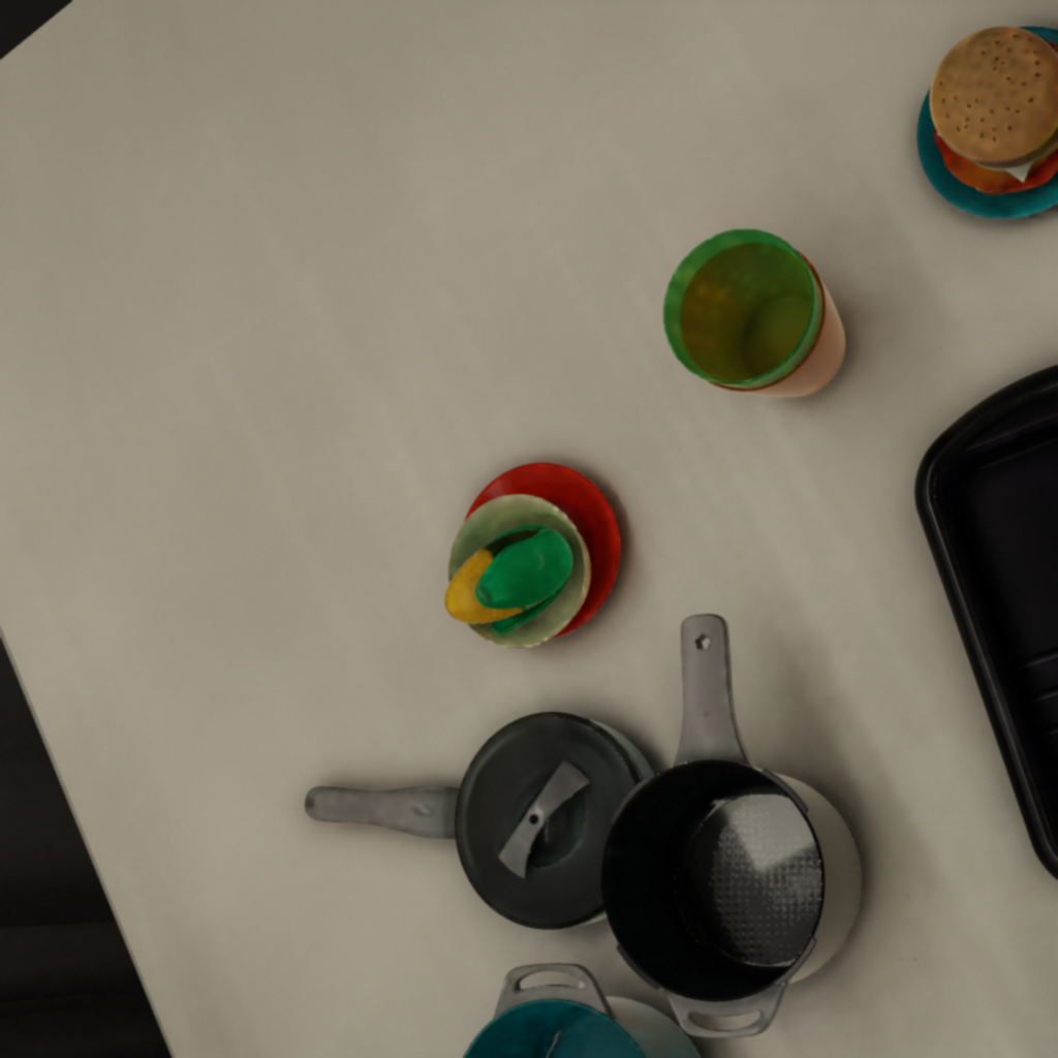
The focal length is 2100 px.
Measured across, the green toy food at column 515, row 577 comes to forty-six millimetres.
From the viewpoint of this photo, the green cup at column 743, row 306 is one thousand ninety-five millimetres away.
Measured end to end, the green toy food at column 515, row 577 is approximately seventy millimetres.
